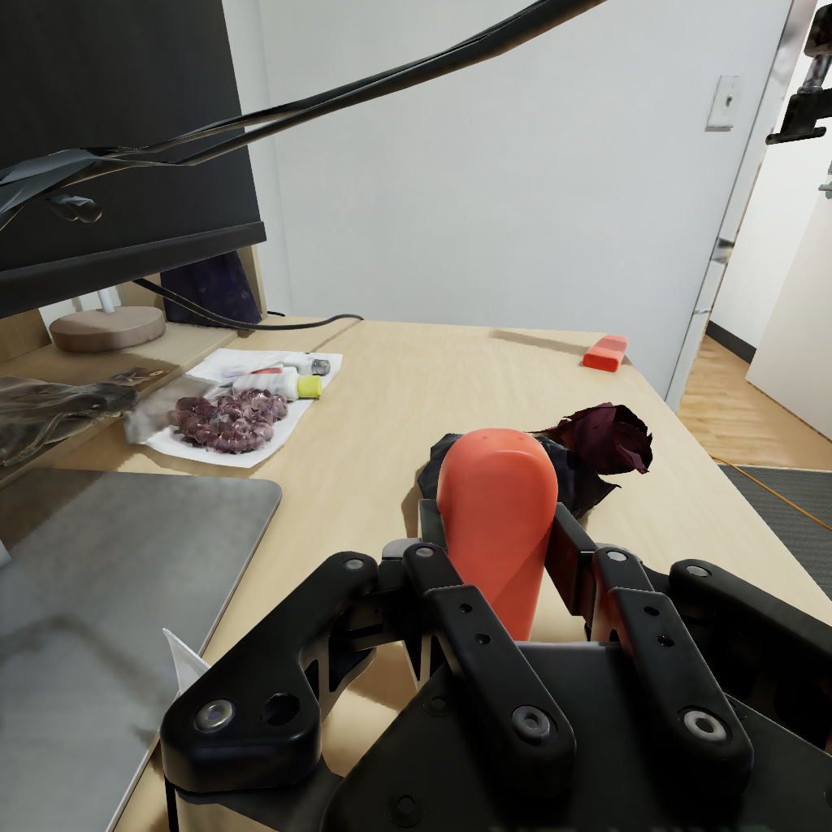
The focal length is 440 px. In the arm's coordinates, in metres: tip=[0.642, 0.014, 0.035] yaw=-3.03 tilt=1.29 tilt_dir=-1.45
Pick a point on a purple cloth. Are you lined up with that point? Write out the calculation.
Purple cloth: at (595, 435)
Going straight down, the gripper lands at: (467, 683)
Offset right in the picture: about 0.091 m
Offset up in the picture: about 0.119 m
Picture right, in the arm's axes = (cos(yaw), sin(yaw)) = (cos(-3.03), sin(-3.03)) = (-0.994, -0.111)
Picture up, in the arm's axes = (-sin(yaw), cos(yaw)) = (0.111, -0.994)
Move = offset right * picture right + offset up * picture up = 0.091 * (-0.994, -0.111) + 0.119 * (0.111, -0.994) = (-0.077, -0.128) m
Target = tip + move = (0.642, 0.014) + (-0.077, -0.128) = (0.565, -0.114) m
Length of the move = sqrt((-0.077)^2 + (-0.128)^2) = 0.149 m
Lined up (within 0.02 m)? 0.149 >= 0.02, so no
